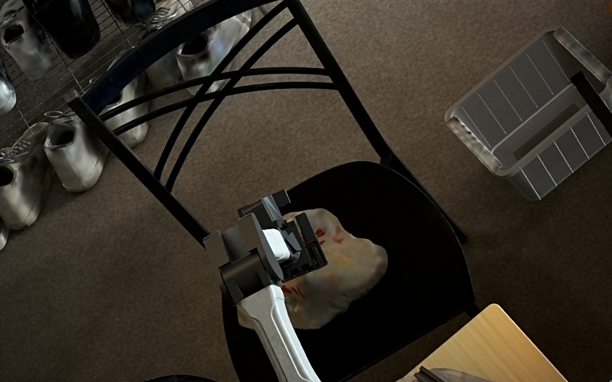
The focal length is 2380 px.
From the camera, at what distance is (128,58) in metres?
4.341

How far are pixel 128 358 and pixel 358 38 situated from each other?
35.06 inches

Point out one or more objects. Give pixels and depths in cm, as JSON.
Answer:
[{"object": "black chair", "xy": [415, 282], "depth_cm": 430.1}]

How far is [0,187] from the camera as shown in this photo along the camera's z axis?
540.1 cm

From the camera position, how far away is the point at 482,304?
189.10 inches

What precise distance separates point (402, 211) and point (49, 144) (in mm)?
1282

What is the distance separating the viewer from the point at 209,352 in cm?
504.9

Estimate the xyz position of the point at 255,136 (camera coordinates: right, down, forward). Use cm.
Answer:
(-11.3, -12.1, 532.3)

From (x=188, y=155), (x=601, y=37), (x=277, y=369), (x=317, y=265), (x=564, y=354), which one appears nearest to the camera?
(x=277, y=369)

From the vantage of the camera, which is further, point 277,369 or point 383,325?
point 383,325

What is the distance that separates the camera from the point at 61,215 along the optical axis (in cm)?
545.8

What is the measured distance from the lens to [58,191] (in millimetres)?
5504

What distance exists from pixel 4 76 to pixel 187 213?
1.155m

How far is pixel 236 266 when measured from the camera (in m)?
3.713

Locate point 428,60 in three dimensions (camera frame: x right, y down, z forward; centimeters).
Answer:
(26.8, -28.7, 521.9)

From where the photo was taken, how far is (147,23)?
5458 mm

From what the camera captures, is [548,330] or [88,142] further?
[88,142]

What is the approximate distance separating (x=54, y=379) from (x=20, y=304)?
0.244 meters
